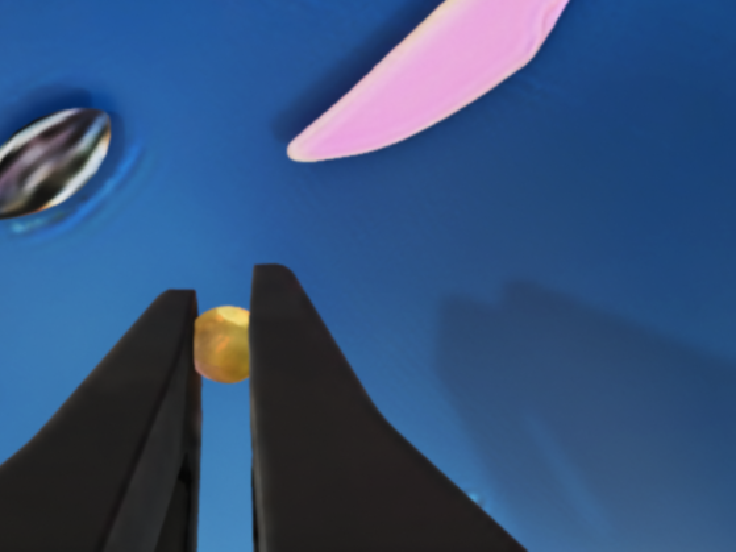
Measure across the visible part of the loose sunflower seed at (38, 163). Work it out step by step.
Actual size ≈ 1.1 cm
Opposite edges: (18, 130), (62, 201)
Size in pixels = √((62 - 18)² + (201 - 130)²) = 84 px
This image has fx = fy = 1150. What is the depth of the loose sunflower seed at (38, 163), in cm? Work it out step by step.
Distance from the camera = focal length × actual size / size in pixels = 1150 × 1.1 / 84 = 15.1 cm
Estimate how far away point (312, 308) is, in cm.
8.9
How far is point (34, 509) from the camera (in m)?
0.06
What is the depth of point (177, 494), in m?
0.10
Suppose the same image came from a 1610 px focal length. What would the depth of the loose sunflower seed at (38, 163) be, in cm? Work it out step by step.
Distance from the camera = focal length × actual size / size in pixels = 1610 × 1.1 / 84 = 21.1 cm
